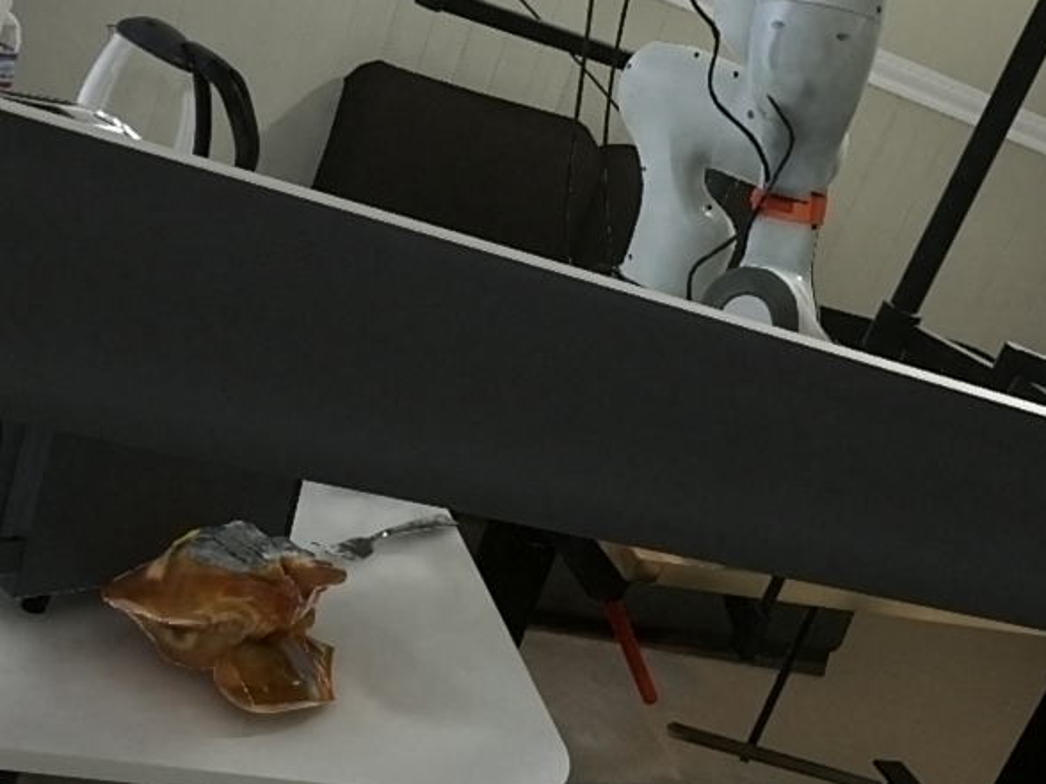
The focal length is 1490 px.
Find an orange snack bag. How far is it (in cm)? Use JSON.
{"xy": [267, 605], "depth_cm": 94.9}
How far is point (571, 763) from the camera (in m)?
2.54
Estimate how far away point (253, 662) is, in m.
0.98
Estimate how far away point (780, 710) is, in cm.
302.4
